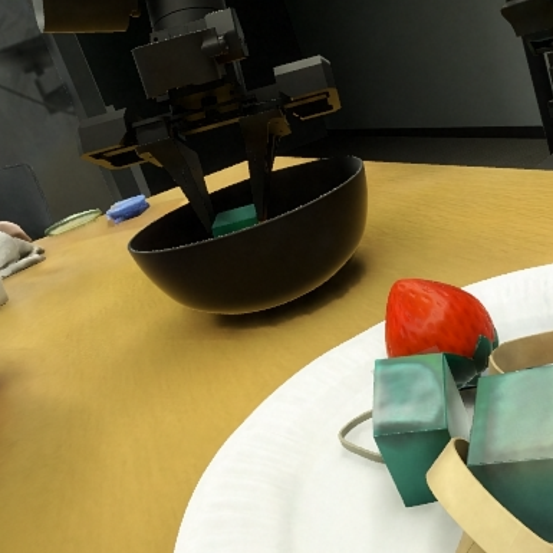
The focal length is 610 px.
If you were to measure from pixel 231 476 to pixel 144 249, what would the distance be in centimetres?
25.1

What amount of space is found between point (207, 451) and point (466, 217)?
266 mm

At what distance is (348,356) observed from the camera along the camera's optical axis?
0.281 metres

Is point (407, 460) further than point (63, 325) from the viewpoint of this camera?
No

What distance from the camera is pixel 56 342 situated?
1.712 feet

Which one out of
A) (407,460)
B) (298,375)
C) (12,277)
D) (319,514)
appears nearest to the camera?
(407,460)

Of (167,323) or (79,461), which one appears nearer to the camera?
(79,461)

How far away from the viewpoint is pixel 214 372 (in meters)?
0.353

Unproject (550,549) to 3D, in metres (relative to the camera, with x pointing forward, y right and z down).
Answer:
(0.143, 0.064, 0.063)

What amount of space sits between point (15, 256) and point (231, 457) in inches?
31.80

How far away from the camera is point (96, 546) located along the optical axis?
248mm

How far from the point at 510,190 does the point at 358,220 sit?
157 mm

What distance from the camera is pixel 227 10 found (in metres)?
0.373

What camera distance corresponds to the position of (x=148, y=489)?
0.886 feet

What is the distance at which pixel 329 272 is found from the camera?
389mm

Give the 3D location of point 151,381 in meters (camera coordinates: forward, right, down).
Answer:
(0.375, -0.072, 0.060)

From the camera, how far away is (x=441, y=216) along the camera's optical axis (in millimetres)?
470
